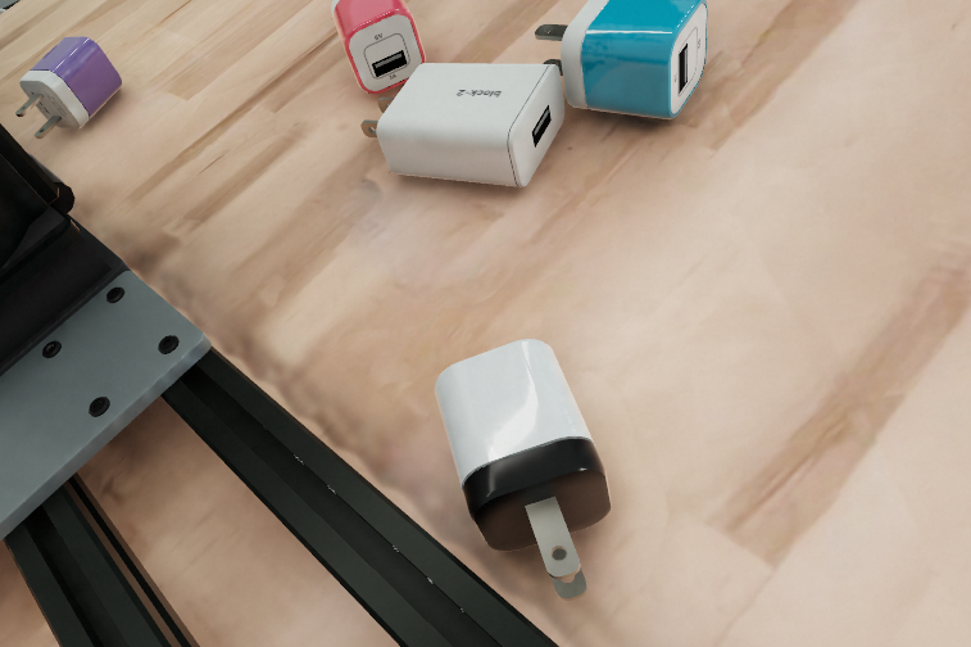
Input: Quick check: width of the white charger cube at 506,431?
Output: About 2.7 centimeters
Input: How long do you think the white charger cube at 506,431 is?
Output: About 5.4 centimeters
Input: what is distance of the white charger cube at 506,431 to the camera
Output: About 14.1 centimeters
